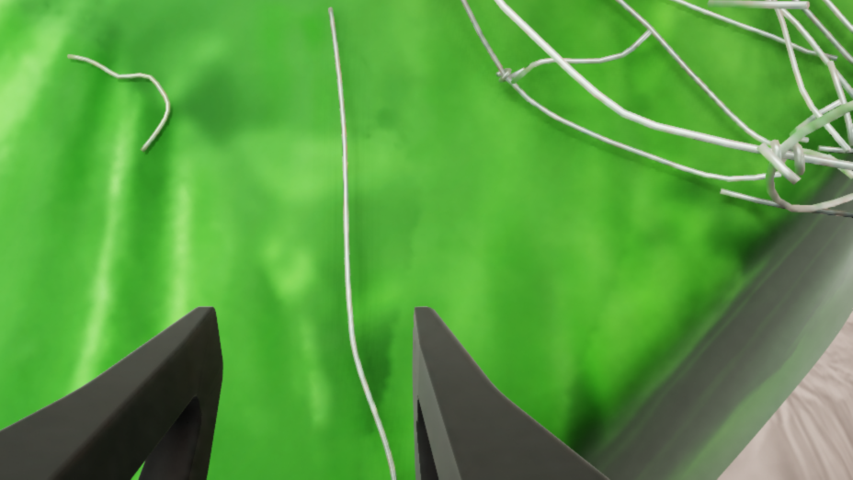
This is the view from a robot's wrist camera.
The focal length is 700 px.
> Based on the wrist camera, what up or down move of the end effector aligns it with pixel (656, 368)?
Down 4.7 cm
> Is the TCP nearer pixel (291, 186) or the loose thin wire at pixel (346, 266)?
The loose thin wire at pixel (346, 266)
> Tell me how much farther the gripper must advance to line up with pixel (656, 368).
Around 4.3 cm
> Could you work out how far sideways the hand must move to line up with pixel (656, 368)?
Right 8.1 cm
